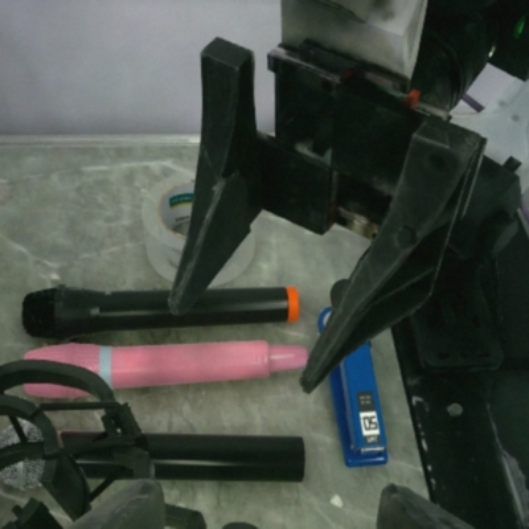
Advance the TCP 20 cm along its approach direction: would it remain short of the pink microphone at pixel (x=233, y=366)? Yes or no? yes
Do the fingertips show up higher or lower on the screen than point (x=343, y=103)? In the shot, the fingertips appear lower than point (x=343, y=103).
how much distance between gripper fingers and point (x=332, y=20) Estimated at 19.5 cm.
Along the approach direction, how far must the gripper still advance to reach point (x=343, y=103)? Estimated 17.4 cm.
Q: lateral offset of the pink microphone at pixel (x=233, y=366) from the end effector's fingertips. Just about 2.4 cm to the left.
